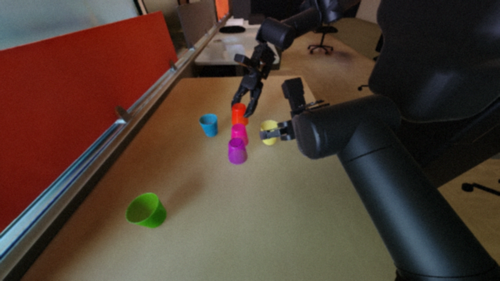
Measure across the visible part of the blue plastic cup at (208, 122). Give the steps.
Real size ~ 10.3 cm
Edge pixels: (208, 113), (208, 136)
Size in pixels = 136 - 113 = 23 px
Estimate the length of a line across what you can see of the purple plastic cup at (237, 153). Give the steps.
Real size ~ 10.5 cm
Edge pixels: (237, 137), (237, 164)
Size in pixels = 164 - 137 = 27 px
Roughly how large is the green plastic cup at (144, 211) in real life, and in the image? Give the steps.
Real size ~ 9.6 cm
Edge pixels: (136, 198), (154, 227)
Size in pixels = sqrt((154 - 136)**2 + (227 - 198)**2) = 34 px
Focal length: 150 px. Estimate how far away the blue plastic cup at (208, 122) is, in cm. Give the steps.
Depth = focal length * real size / size in pixels = 150 * 10.3 / 23 = 67.2 cm
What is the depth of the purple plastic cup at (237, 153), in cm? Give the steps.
Depth = focal length * real size / size in pixels = 150 * 10.5 / 27 = 58.3 cm
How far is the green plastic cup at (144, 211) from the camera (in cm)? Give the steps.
Depth = focal length * real size / size in pixels = 150 * 9.6 / 34 = 42.4 cm
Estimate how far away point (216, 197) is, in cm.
49.6
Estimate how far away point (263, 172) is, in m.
0.555
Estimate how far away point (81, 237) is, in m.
0.425
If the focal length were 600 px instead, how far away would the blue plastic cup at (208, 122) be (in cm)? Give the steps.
Depth = focal length * real size / size in pixels = 600 * 10.3 / 23 = 268.7 cm
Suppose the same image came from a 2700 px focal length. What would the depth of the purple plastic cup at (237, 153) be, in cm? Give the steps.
Depth = focal length * real size / size in pixels = 2700 * 10.5 / 27 = 1050.0 cm
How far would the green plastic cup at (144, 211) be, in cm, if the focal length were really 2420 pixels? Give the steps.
Depth = focal length * real size / size in pixels = 2420 * 9.6 / 34 = 683.3 cm
